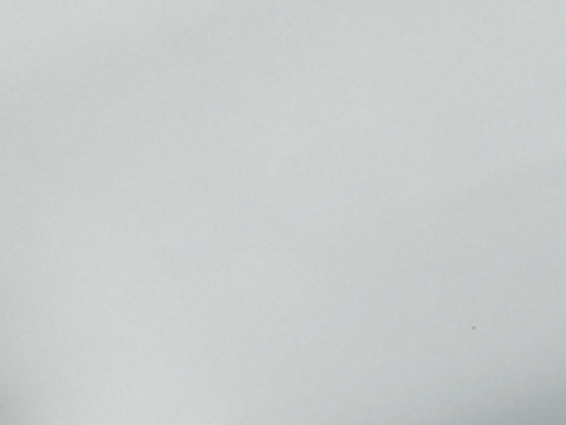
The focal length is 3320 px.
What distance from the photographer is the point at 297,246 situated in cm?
38.0

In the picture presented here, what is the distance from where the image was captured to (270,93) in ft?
1.30

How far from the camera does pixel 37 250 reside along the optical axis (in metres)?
0.38

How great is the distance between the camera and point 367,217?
383 mm

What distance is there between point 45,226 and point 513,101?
0.06m

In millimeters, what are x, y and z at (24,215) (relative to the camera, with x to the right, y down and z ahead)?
(-30, 0, 382)

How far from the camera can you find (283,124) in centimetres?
39.2

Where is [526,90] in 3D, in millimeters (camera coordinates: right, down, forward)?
(29, -15, 397)

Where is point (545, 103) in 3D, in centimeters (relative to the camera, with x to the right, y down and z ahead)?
(3.1, -1.3, 39.6)

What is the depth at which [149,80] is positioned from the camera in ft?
1.30

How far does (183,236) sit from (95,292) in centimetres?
1.3

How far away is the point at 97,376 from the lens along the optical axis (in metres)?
0.37

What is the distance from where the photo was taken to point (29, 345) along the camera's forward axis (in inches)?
14.55

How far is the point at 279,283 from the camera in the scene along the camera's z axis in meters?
0.38
